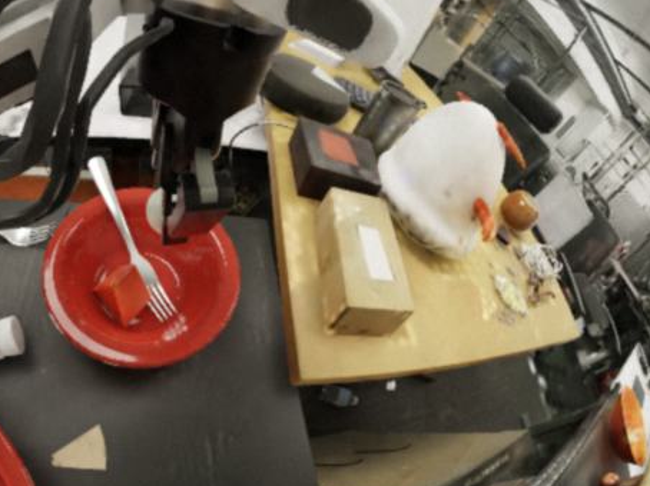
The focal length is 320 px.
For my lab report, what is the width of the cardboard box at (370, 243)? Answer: Approximately 3.8 inches
